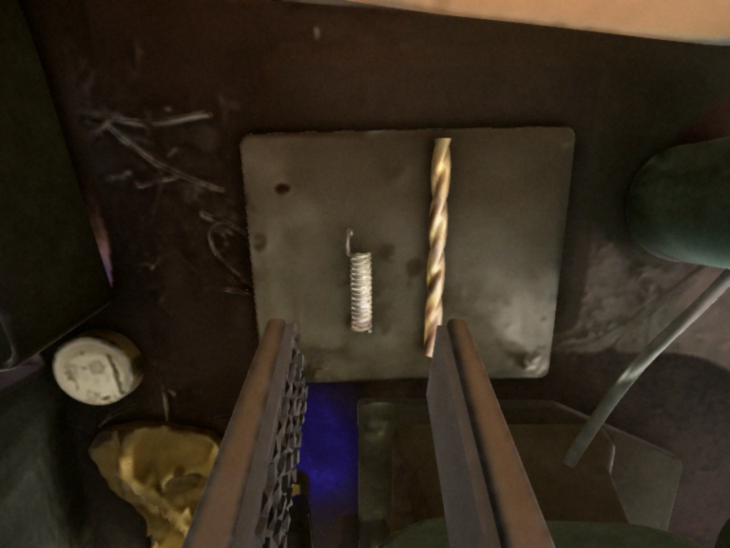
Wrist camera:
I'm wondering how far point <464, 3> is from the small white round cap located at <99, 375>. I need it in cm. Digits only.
27.2

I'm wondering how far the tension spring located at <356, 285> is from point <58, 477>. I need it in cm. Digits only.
23.7

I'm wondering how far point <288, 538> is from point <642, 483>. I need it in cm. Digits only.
24.5

